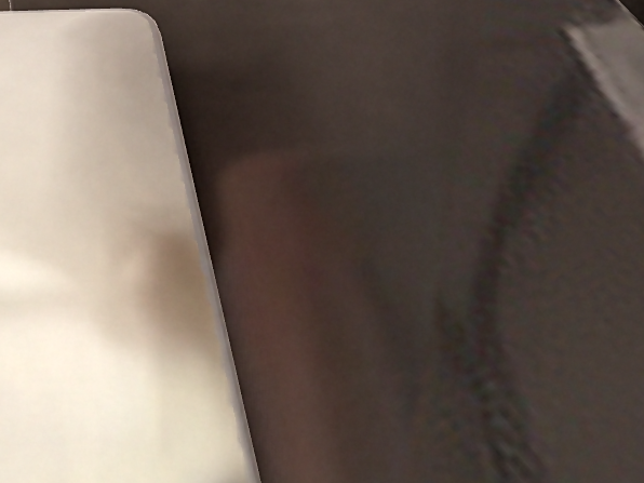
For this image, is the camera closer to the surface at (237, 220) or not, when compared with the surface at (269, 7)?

Yes.

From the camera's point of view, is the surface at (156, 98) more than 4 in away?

Yes.

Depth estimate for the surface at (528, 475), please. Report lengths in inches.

6.0 in.

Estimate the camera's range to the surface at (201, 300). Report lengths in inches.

5.7 in.

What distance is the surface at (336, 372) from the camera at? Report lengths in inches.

6.3 in.

